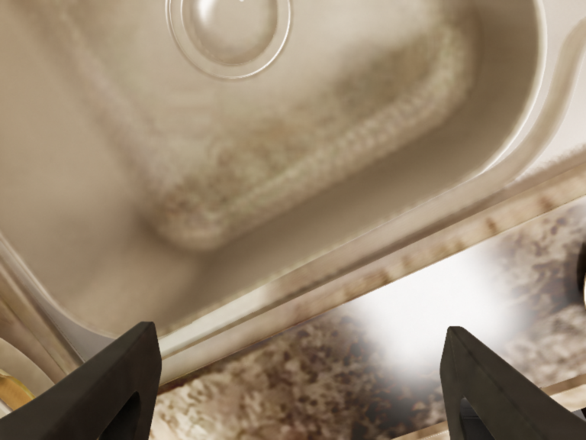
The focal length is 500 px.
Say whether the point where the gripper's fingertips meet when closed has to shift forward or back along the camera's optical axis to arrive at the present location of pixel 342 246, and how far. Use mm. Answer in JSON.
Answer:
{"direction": "forward", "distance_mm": 183}

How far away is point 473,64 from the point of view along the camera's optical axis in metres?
0.38

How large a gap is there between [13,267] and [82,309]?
0.05 metres

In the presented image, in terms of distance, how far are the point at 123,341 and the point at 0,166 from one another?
0.32 meters

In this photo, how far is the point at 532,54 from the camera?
251mm

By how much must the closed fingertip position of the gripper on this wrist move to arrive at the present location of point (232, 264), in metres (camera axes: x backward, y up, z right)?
(-0.277, -0.007, -0.049)

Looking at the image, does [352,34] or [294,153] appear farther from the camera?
[294,153]

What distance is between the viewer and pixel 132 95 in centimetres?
46.2

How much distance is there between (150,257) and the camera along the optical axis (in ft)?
1.43

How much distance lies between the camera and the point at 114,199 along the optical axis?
44.0 cm

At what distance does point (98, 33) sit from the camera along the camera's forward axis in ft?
1.47

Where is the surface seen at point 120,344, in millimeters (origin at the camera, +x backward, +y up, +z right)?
(-95, -24, -33)

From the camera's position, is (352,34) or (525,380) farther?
(352,34)

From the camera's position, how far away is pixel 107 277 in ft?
1.29

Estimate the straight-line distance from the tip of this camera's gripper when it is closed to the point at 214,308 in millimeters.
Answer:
223

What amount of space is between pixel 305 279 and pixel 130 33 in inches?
11.64

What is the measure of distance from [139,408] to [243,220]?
14.56 inches

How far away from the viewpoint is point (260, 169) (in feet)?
1.52

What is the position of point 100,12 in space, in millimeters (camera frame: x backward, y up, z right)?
(-443, 185, -172)

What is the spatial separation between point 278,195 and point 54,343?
217mm

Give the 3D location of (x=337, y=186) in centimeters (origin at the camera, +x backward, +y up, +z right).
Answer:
(-41.5, 2.8, 3.7)

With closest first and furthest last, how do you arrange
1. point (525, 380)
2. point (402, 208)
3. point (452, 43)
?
point (525, 380) < point (402, 208) < point (452, 43)

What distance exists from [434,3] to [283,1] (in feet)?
0.41

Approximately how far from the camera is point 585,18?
9.16 inches

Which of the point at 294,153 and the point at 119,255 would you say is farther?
the point at 294,153

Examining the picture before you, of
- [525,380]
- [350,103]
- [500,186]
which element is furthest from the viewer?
[350,103]

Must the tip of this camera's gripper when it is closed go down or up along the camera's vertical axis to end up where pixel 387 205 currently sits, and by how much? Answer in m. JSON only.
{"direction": "up", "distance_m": 0.036}
